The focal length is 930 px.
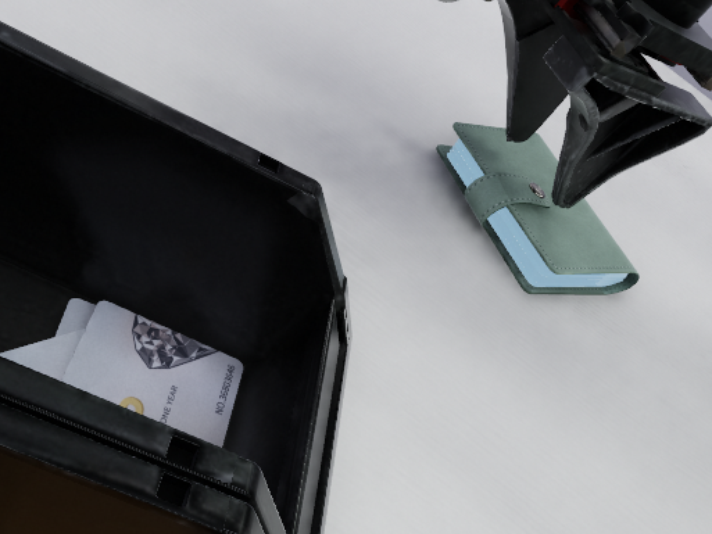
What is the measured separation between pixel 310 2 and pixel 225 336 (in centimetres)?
29.8

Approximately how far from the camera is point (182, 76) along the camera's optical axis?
1.437 feet

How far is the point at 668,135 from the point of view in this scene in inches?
16.84

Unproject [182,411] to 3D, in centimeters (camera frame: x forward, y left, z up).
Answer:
(29.6, 5.6, -4.6)

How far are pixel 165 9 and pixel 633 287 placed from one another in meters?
0.289

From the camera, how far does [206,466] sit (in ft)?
0.642

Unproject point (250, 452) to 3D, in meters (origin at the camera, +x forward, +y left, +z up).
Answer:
(0.289, 0.033, -0.058)

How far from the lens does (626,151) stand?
442 millimetres

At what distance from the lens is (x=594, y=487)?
15.11 inches

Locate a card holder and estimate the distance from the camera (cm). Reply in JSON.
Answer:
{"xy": [493, 178], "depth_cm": 47.4}

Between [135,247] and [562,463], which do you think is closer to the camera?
[135,247]

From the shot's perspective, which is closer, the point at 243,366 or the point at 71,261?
the point at 71,261

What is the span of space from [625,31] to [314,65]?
0.666ft

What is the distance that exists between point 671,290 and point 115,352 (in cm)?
35.1

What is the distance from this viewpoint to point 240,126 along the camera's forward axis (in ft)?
1.424

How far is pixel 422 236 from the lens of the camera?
44.7 centimetres

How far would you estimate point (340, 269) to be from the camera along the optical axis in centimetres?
30.6

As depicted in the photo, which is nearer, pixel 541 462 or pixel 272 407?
pixel 272 407

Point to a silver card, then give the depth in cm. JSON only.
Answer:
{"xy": [78, 308], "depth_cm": 30.7}
